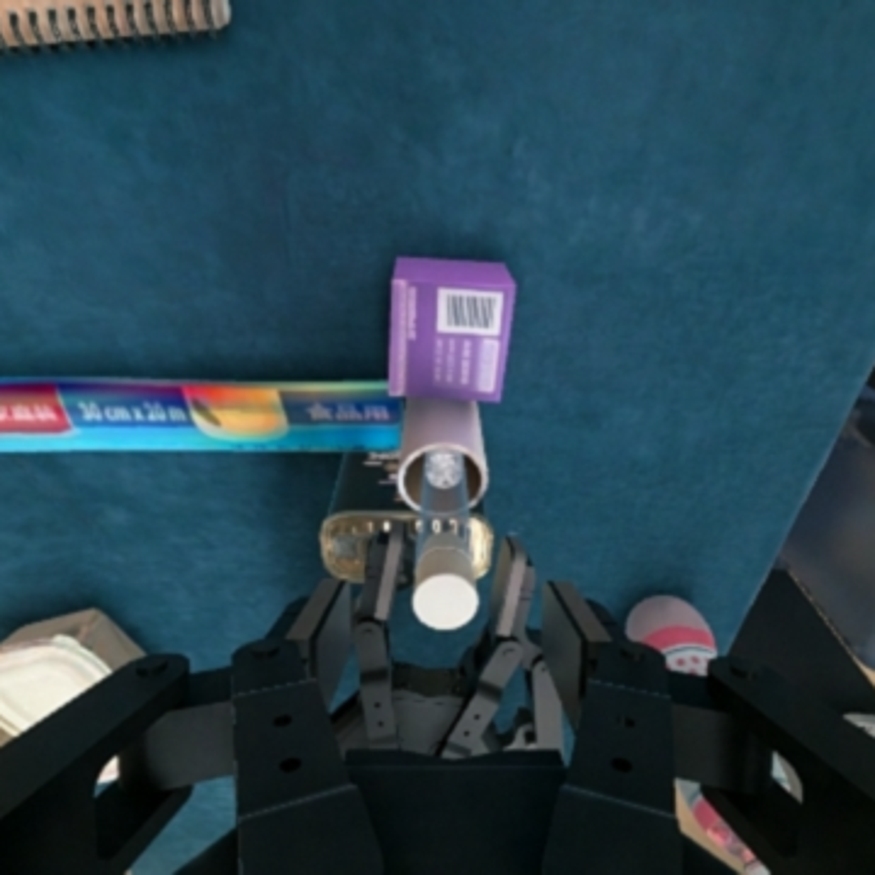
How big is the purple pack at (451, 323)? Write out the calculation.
True span ≈ 7.7 cm
Opposite edges: (447, 398), (455, 260)
Span in pixels = √((455 - 447)² + (398 - 260)²) = 138 px
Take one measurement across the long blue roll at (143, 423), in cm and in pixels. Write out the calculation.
True span ≈ 4.2 cm
Opposite edges: (143, 379), (143, 449)
Span in pixels = 449 - 379 = 70 px
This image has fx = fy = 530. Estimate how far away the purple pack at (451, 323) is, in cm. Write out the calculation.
Distance = focal length · true span / span in pixels = 530 · 7.7 / 138 = 29.6 cm
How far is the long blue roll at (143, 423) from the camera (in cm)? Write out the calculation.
Distance = focal length · true span / span in pixels = 530 · 4.2 / 70 = 31.8 cm
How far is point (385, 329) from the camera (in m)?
0.329
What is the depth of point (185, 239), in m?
0.297
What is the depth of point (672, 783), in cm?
6.2
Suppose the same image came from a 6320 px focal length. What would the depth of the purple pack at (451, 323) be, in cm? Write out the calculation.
Distance = focal length · true span / span in pixels = 6320 · 7.7 / 138 = 352.6 cm
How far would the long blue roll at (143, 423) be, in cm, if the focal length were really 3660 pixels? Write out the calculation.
Distance = focal length · true span / span in pixels = 3660 · 4.2 / 70 = 219.6 cm
